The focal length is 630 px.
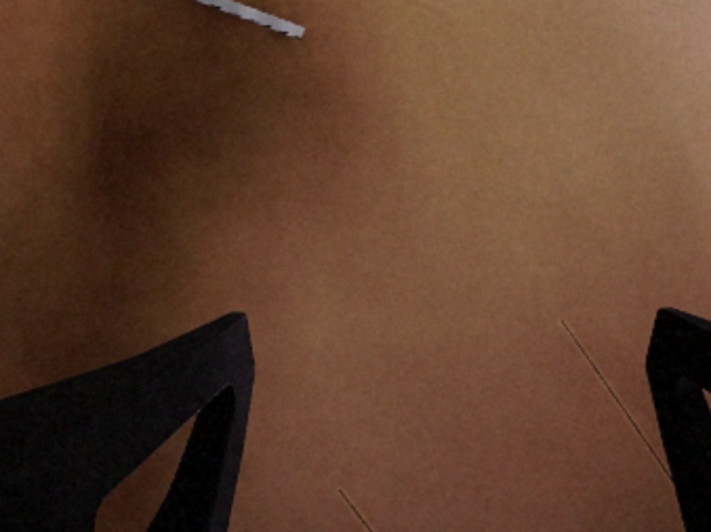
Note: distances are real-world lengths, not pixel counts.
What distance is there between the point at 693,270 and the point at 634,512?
127 millimetres

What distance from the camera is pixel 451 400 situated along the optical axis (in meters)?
0.256

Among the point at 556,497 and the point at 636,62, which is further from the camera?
the point at 636,62

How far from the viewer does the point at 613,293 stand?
280 mm

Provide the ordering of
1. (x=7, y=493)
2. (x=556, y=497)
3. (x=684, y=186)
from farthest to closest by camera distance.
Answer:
(x=684, y=186) > (x=556, y=497) > (x=7, y=493)

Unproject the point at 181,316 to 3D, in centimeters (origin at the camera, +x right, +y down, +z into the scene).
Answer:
(-7.0, 2.1, 24.7)

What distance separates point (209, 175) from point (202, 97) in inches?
1.50

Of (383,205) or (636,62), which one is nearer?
(383,205)

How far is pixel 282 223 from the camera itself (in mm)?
263

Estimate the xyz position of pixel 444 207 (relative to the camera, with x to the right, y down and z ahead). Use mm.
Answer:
(40, -26, 276)

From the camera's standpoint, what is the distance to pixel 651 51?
32.1 centimetres

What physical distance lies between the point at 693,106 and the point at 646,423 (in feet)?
0.607

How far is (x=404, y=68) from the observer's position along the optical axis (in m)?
0.290

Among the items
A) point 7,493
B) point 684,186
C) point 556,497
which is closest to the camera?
point 7,493

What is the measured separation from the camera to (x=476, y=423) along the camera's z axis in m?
0.256

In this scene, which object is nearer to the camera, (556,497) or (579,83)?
(556,497)

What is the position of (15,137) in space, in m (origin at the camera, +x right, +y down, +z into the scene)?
(-0.155, -0.053, 0.251)

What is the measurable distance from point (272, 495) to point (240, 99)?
0.558 feet

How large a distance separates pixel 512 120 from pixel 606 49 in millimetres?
84

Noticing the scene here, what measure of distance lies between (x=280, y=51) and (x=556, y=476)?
231mm

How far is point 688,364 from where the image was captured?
0.307 ft

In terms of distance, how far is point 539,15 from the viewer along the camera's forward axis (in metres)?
0.313

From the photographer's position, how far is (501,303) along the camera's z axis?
0.886ft
